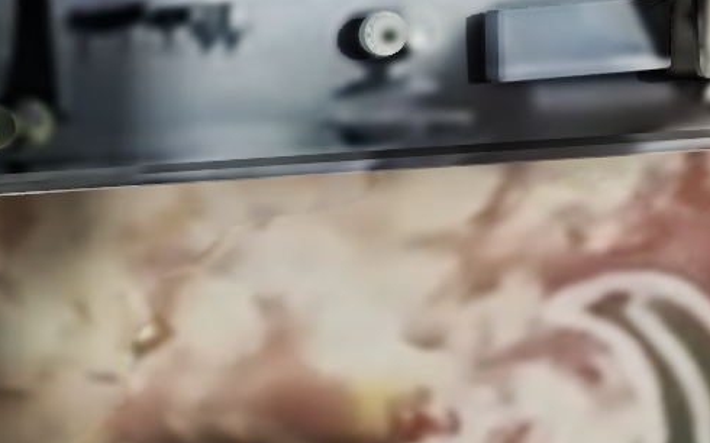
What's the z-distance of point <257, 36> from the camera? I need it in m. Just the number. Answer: 0.118
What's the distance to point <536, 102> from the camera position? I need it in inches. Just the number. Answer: 4.8
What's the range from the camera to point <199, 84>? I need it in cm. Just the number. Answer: 11.8
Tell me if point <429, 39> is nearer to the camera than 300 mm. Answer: Yes
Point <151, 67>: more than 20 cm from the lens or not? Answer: No
